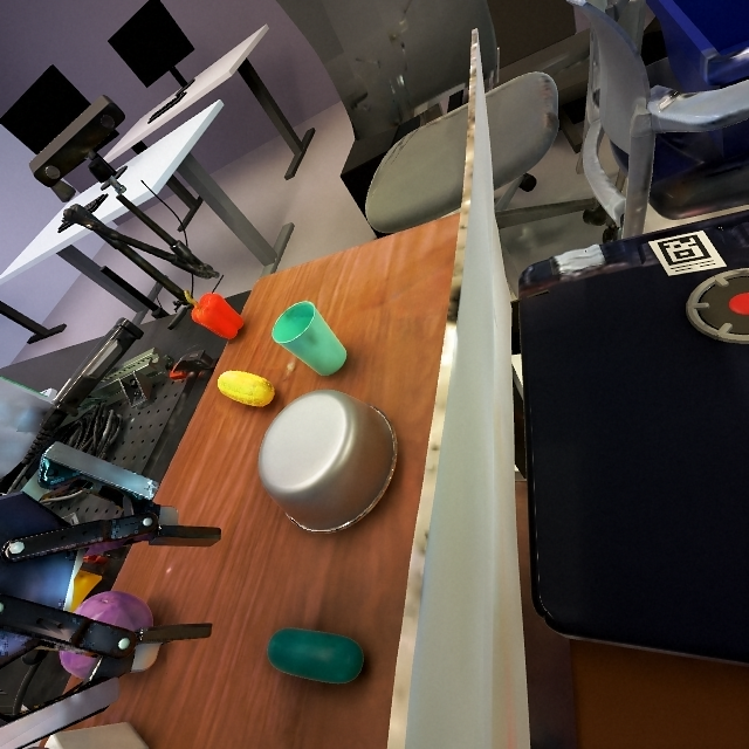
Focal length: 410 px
**Question:** Can you estimate how long the turquoise cup is?
[1] 11.6 cm [2] 7.8 cm
**Answer:** 2

**Question:** When you look at this photo, can you tell me which of the two, the silver bowl or the yellow corn, is positioned farther away from the camera that took it?
[1] the yellow corn [2] the silver bowl
**Answer:** 1

**Question:** Can the hand, opened 9.9 cm, get around the turquoise cup?
[1] Yes [2] No
**Answer:** 1

